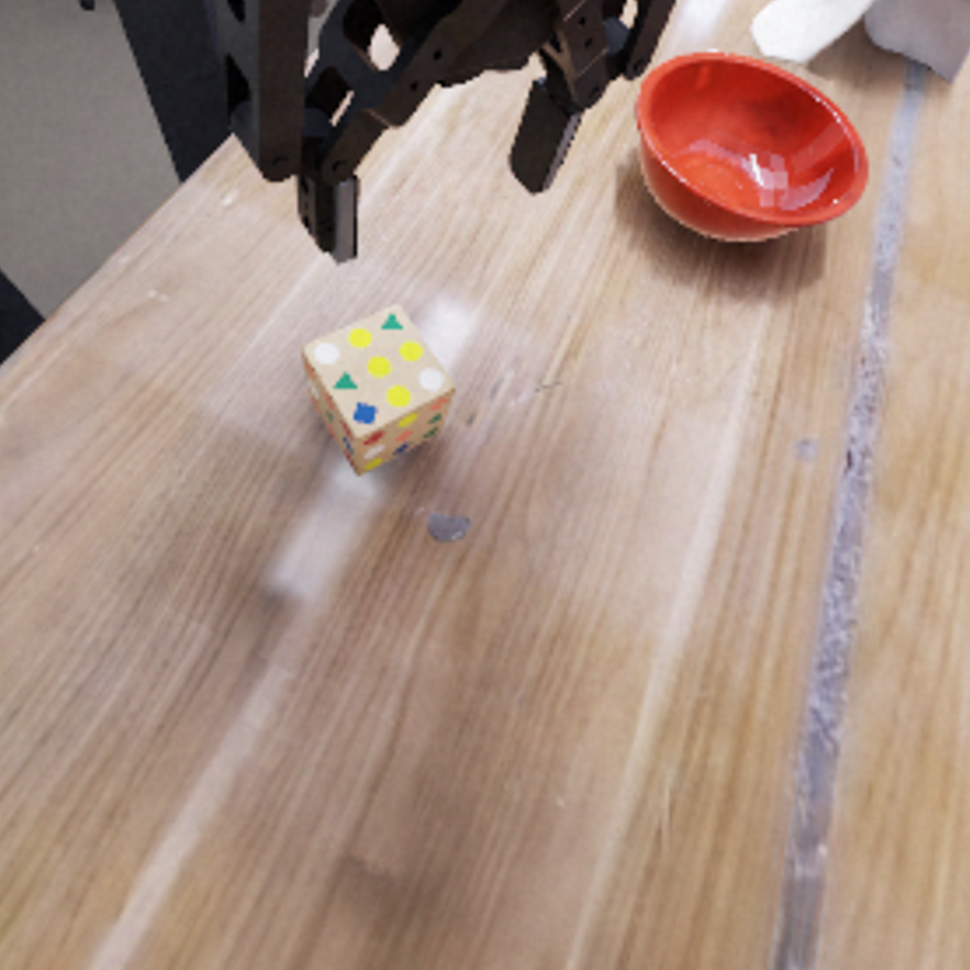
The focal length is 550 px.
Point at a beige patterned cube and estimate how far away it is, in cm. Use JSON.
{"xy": [411, 400], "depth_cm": 26.5}
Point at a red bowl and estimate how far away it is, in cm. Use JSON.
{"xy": [772, 180], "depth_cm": 42.8}
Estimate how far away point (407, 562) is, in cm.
29.1
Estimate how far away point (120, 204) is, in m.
1.427
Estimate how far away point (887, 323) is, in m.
0.395
